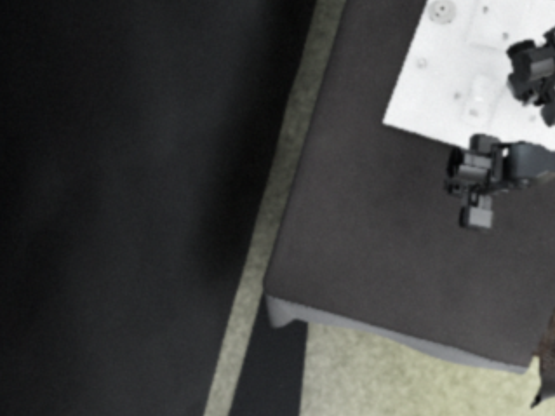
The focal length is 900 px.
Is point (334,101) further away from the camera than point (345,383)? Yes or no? No.
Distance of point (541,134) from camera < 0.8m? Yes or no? No.
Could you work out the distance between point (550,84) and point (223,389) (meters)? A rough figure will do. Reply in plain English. The direct distance between point (550,84) and point (223,389) works out to 1.4m.
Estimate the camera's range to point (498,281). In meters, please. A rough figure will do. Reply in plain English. Point (498,281) has a depth from the camera of 1.8m.
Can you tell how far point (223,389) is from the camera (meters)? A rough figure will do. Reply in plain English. The distance from the camera to point (223,389) is 2.7m.
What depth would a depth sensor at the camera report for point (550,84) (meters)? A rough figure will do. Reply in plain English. Measured from the camera, point (550,84) is 1.7m away.
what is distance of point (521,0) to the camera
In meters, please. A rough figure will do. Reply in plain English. Point (521,0) has a depth from the camera of 1.9m.
